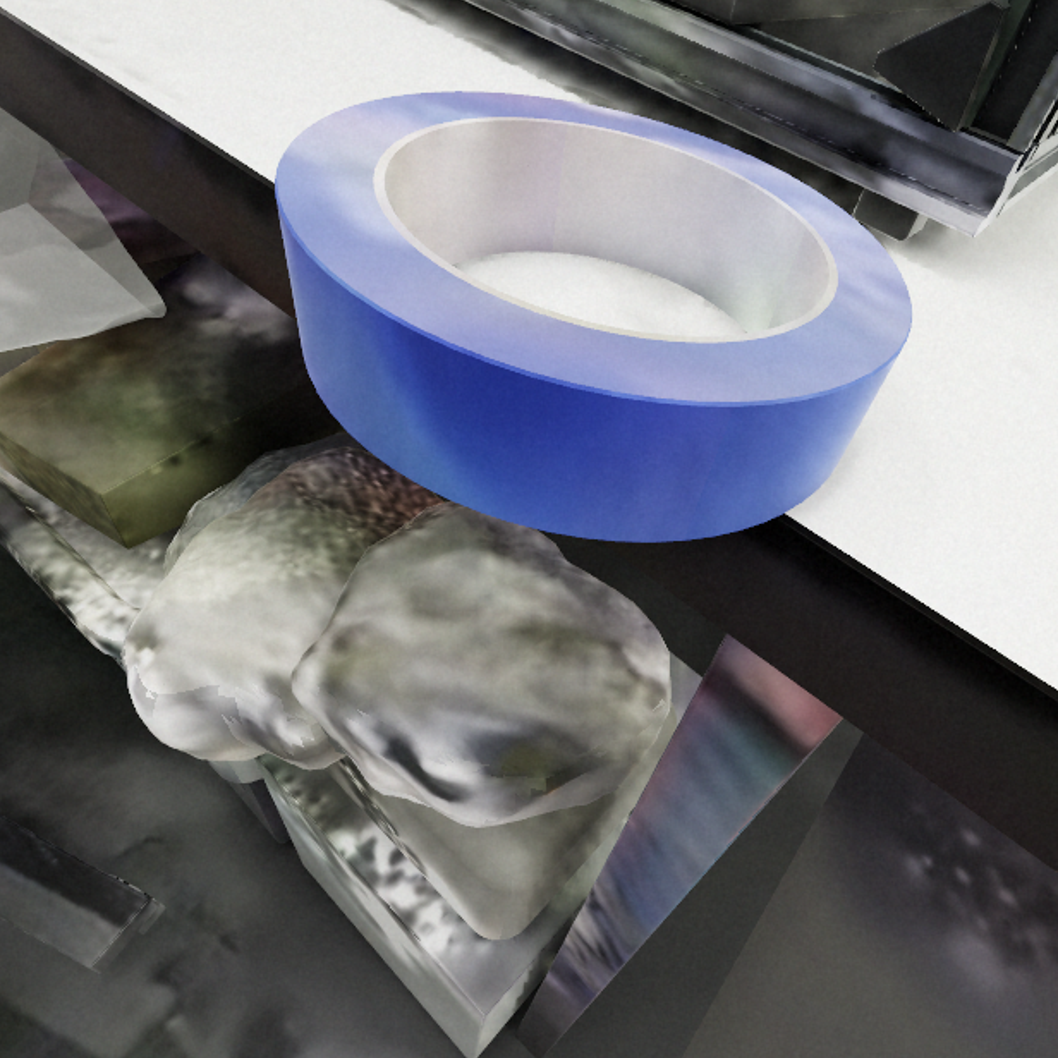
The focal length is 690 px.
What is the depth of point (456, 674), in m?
0.346
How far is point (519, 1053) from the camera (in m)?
0.779
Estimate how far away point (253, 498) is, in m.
0.441
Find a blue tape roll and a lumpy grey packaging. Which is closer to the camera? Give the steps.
Blue tape roll: pixel (608, 177), depth ≈ 14.4 cm
Lumpy grey packaging: pixel (401, 608), depth ≈ 36.8 cm
Comparison: 14.4 < 36.8
Closer: blue tape roll
